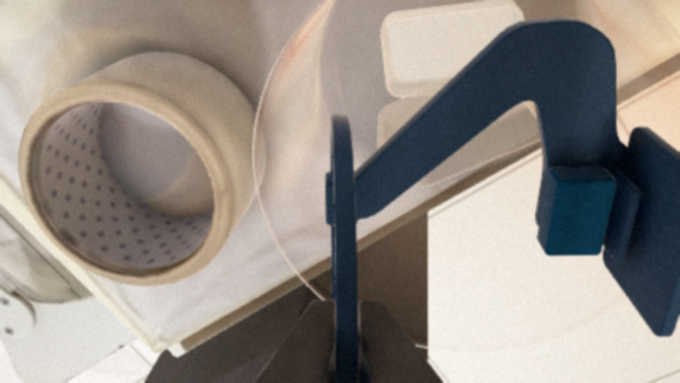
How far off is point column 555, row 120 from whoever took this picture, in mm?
141
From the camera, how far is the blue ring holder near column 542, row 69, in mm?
136
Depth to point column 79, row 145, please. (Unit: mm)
282
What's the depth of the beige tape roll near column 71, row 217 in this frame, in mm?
272
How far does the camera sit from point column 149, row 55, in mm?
270
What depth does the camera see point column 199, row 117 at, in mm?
239
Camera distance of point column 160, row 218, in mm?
308
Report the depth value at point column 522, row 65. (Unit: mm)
135
